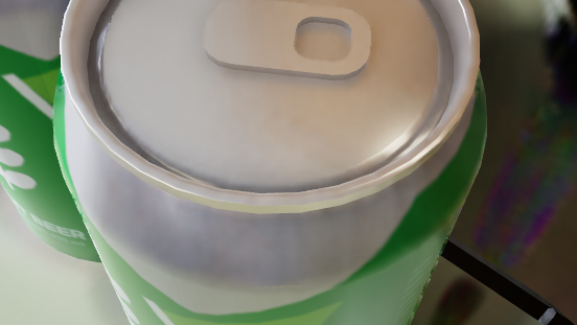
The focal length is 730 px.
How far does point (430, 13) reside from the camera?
0.102 metres

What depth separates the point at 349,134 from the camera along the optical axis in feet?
0.291

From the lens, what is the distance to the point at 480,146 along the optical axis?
9.8cm

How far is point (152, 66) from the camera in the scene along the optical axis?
0.094 meters

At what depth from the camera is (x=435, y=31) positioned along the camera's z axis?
0.100 meters

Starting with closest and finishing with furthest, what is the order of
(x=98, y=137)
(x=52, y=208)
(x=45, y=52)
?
(x=98, y=137), (x=45, y=52), (x=52, y=208)

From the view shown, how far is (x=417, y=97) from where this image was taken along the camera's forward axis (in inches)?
3.62

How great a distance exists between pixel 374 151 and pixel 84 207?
38 mm

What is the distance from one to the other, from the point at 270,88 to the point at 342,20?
1.4 cm

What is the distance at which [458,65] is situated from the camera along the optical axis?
0.095 metres

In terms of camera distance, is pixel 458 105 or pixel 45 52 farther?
pixel 45 52

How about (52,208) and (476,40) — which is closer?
(476,40)

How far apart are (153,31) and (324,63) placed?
24mm

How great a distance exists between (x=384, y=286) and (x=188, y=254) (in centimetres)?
2.7

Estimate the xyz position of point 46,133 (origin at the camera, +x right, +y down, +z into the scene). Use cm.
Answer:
(-4.6, -0.6, 14.0)

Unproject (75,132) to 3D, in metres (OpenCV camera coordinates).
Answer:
(-0.027, -0.004, 0.092)

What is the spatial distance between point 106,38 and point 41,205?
0.270 ft

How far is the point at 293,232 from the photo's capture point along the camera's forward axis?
0.084 meters

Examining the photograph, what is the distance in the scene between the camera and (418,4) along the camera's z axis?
0.331ft

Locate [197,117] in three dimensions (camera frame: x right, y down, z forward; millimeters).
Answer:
(-11, -6, 90)

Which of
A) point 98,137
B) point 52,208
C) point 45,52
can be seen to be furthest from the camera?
point 52,208
